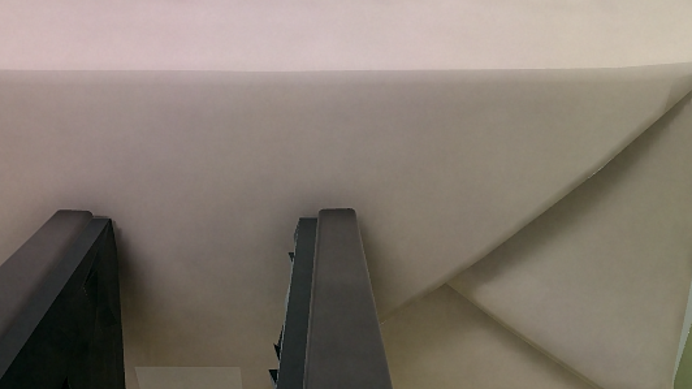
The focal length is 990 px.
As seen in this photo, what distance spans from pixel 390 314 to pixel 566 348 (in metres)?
0.023

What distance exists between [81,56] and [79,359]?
0.030 metres

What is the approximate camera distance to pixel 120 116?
102 mm

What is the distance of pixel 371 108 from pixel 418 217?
1.5cm

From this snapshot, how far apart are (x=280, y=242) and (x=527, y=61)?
33 mm

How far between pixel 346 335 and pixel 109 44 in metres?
0.043

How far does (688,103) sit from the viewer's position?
0.102m

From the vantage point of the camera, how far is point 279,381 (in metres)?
0.073

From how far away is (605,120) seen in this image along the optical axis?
10.3cm

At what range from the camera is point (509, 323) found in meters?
0.122

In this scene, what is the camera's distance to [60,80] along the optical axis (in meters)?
0.100

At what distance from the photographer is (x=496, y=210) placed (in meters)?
0.109

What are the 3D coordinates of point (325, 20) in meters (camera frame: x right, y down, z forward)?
(-0.002, -0.018, 0.105)

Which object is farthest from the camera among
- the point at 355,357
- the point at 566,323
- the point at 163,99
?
the point at 566,323

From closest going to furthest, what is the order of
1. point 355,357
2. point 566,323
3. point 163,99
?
point 355,357
point 163,99
point 566,323

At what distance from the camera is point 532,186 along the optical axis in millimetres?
107

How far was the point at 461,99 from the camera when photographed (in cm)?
10.1

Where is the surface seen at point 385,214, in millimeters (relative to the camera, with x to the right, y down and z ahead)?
(4, 2, 109)

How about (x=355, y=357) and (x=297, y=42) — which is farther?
(x=297, y=42)

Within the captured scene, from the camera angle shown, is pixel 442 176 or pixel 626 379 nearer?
pixel 442 176

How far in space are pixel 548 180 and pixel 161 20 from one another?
4.5 centimetres

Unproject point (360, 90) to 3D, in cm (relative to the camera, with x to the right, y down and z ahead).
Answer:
(0.2, -1.1, 10.1)

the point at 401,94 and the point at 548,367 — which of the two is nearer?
the point at 401,94
